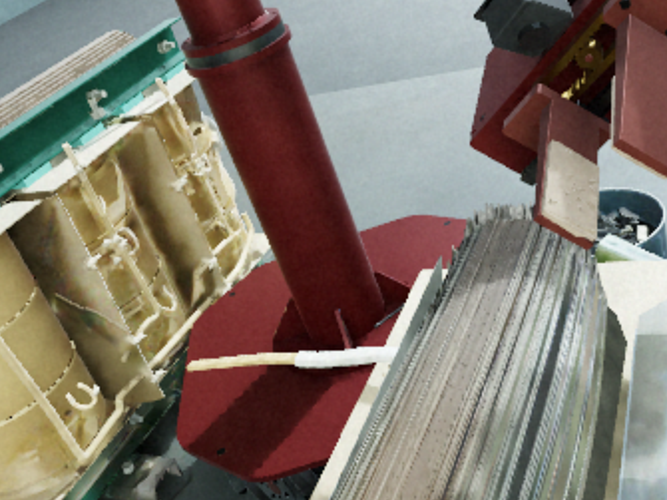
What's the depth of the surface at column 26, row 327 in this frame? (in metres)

1.271 m

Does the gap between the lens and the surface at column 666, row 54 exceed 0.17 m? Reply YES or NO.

YES

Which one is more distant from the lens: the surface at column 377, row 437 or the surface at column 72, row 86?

the surface at column 72, row 86

